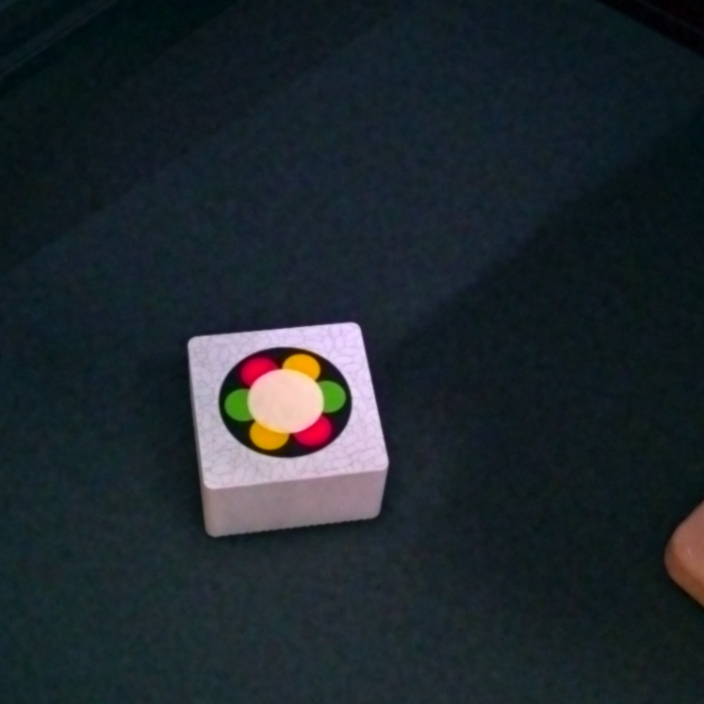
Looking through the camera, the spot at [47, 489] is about two hundred seventy-one millimetres away.
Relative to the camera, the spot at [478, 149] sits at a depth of three hundred thirty-nine millimetres.
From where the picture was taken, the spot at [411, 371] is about two hundred ninety-five millimetres away.
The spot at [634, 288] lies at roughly three hundred fifteen millimetres from the camera.
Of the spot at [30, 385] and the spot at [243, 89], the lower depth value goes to the spot at [30, 385].
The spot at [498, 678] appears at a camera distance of two hundred fifty-three millimetres.
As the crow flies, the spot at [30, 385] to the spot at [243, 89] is one hundred ten millimetres.
